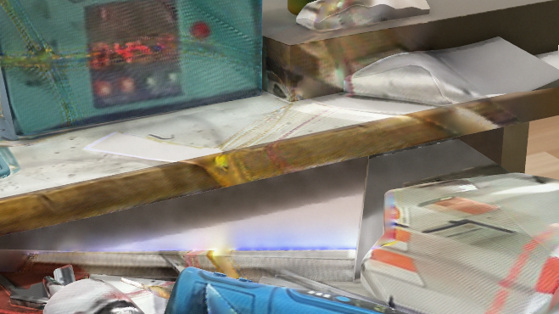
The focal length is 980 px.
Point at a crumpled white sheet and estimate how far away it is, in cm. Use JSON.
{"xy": [498, 60], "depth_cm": 60.3}
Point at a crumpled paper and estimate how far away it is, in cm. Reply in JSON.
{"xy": [352, 8], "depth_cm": 59.3}
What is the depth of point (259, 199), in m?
0.548
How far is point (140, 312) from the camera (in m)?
0.447
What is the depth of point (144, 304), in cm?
48.1
